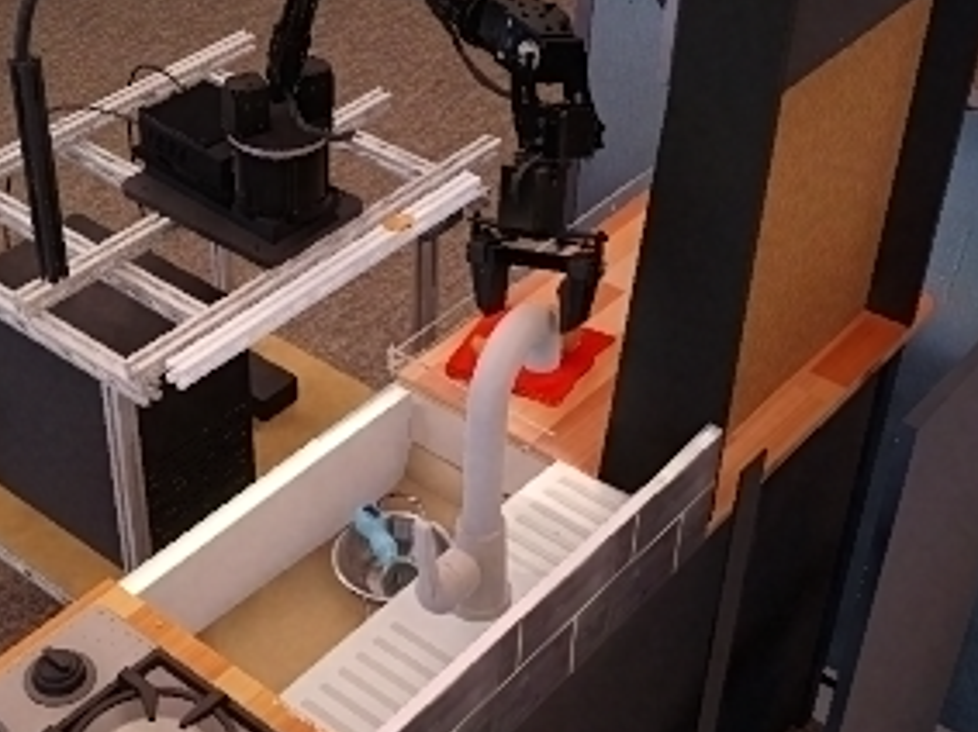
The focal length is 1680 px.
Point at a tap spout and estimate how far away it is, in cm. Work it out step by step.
Location: (485, 412)
Opposite edges: (463, 514), (539, 304)
Size in the image = √((539 − 463)² + (514 − 304)²) = 223 px
True size ≈ 15.4 cm
Distance from the camera = focal length × true size ÷ size in the image = 1680 × 15.4 ÷ 223 = 116.0 cm
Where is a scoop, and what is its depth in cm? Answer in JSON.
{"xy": [385, 550], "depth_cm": 132.3}
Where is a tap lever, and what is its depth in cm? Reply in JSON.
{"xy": [440, 578], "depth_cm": 112.5}
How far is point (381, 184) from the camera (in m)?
2.62
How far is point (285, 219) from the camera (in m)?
1.52
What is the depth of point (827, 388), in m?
1.38
